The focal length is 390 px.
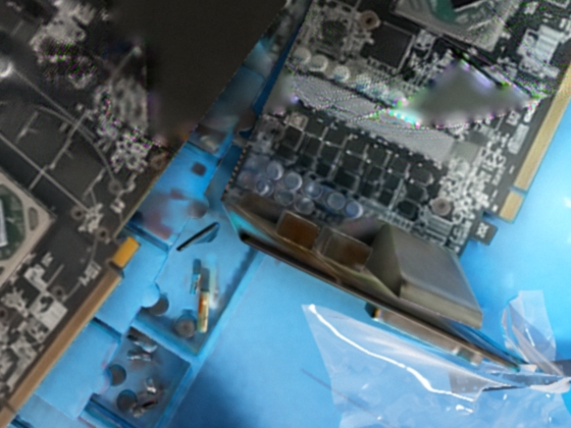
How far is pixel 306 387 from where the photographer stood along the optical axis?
17.7 centimetres

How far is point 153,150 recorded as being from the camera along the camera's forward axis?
141 millimetres

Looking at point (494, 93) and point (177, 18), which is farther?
point (494, 93)

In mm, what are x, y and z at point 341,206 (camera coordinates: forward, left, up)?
(155, -18, 4)

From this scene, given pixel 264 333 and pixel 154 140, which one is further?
pixel 264 333

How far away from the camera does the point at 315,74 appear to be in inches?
6.03

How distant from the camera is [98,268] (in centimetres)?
14.5

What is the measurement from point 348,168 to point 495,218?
6.4 cm

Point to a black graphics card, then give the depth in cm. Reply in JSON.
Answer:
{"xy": [86, 132], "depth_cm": 13.7}

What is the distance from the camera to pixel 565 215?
181 mm

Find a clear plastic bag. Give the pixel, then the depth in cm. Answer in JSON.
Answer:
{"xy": [395, 390], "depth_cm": 17.8}

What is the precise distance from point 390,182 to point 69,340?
14.2 cm

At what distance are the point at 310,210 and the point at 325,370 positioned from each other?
0.070 meters

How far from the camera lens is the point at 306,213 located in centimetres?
15.3

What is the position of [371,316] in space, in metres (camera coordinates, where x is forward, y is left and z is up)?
(0.137, -0.025, -0.031)

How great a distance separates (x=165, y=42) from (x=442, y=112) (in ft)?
0.366

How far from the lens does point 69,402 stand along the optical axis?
0.156 metres

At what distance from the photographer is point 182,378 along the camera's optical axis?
0.172 meters
